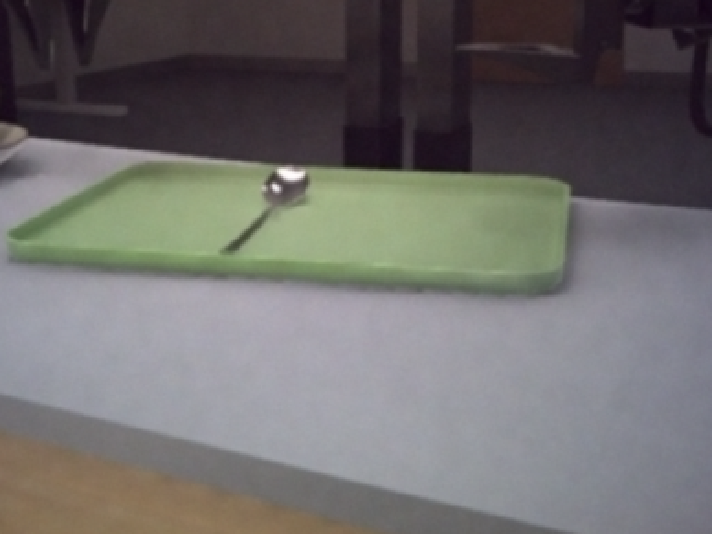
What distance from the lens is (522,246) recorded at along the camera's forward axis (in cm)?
75.7

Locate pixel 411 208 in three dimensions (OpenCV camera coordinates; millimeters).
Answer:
(43, -46, 857)

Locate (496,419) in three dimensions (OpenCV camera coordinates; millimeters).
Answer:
(64, 69, 503)

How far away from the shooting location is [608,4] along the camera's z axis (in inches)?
27.61

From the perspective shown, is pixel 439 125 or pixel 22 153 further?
pixel 439 125

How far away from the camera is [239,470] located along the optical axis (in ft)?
1.551

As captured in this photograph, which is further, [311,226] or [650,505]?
[311,226]

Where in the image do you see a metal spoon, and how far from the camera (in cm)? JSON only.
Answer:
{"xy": [290, 182], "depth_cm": 89.1}

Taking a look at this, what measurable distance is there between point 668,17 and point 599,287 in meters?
0.183

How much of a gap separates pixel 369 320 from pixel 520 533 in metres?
0.225

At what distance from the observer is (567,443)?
48.0cm

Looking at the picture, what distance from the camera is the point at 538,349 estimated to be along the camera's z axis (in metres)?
0.584

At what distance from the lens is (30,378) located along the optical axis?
21.44 inches

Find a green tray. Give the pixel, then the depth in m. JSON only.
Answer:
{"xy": [503, 219], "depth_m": 0.826}

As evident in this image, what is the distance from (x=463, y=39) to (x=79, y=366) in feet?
2.901

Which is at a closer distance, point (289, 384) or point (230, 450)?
point (230, 450)

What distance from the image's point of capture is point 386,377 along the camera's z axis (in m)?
0.549

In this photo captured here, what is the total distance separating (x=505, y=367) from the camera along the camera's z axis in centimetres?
56.0

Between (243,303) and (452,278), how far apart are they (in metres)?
0.127
